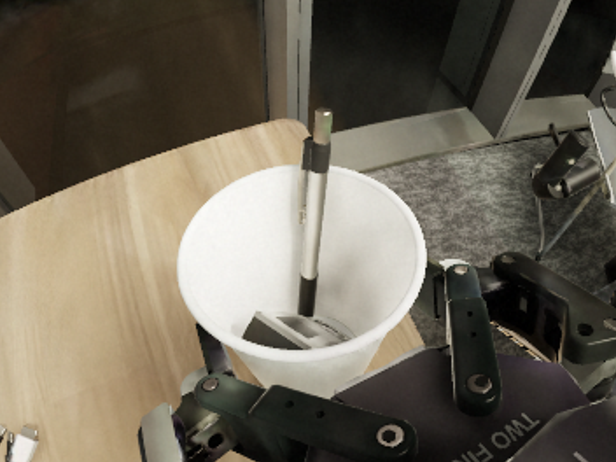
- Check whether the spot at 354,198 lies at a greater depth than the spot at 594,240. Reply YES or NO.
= NO
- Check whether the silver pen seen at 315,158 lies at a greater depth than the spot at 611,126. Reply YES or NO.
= NO
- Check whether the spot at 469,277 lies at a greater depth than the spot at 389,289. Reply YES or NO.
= NO
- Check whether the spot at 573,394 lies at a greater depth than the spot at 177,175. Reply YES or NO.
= NO
